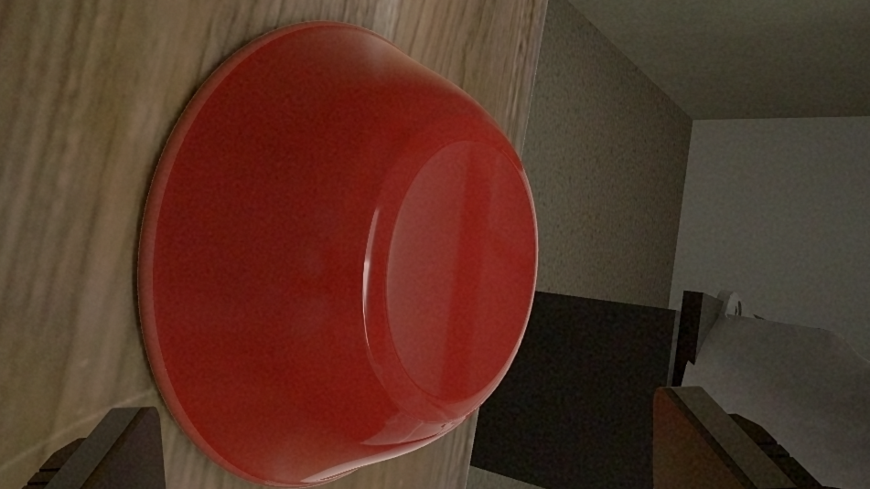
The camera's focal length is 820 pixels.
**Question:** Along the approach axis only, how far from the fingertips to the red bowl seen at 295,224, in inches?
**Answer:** about 3.0 in

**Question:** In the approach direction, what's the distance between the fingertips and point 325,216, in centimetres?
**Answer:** about 7.6 cm

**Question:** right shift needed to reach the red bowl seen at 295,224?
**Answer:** no

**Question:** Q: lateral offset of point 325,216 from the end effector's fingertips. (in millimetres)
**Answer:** left by 21 mm

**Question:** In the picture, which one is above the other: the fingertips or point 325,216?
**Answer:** point 325,216

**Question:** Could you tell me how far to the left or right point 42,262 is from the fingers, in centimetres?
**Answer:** left by 9.2 cm

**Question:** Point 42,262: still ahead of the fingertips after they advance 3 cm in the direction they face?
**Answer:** yes

